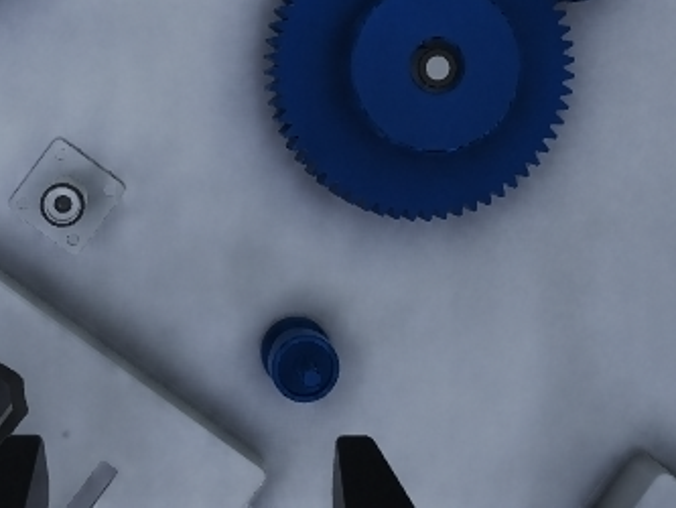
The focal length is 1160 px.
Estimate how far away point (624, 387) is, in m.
0.249
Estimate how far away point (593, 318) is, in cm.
24.8
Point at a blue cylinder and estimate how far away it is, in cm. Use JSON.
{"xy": [297, 348], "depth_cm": 22.9}
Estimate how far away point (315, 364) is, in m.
0.229
